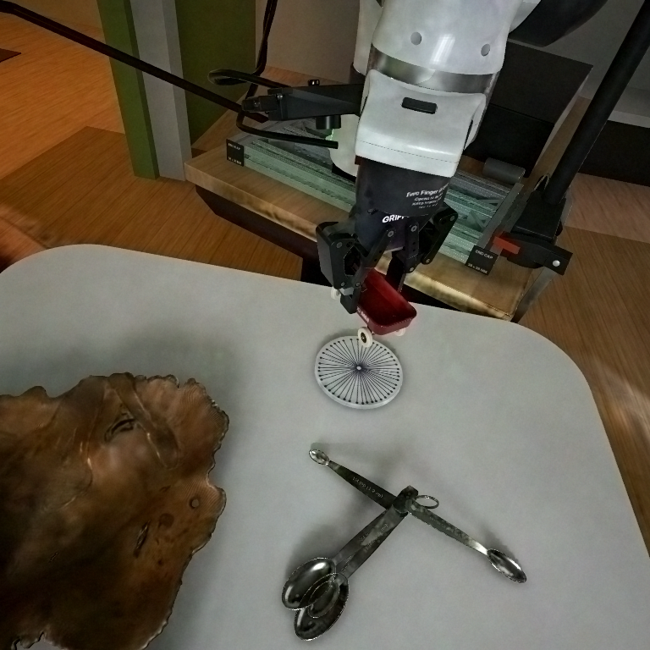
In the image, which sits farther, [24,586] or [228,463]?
[228,463]

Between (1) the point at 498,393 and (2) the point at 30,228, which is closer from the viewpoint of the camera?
(1) the point at 498,393

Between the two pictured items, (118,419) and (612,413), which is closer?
(118,419)

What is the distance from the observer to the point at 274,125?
2.806 feet

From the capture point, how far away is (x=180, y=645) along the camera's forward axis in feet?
1.023

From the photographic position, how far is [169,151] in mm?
2071

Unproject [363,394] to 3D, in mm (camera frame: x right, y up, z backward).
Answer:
(42, -77, -473)

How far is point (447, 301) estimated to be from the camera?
640 millimetres

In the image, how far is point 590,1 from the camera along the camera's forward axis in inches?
11.74

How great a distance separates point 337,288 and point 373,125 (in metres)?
0.159

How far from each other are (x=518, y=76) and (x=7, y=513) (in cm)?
123.1

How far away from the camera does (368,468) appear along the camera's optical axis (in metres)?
0.423

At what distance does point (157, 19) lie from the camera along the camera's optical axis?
1687 millimetres

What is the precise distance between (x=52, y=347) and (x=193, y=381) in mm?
193

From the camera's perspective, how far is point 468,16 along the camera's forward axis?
0.241 m

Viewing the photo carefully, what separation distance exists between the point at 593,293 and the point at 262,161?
1743 millimetres

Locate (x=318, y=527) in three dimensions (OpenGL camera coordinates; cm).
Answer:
(-0.6, -17.9, -37.9)
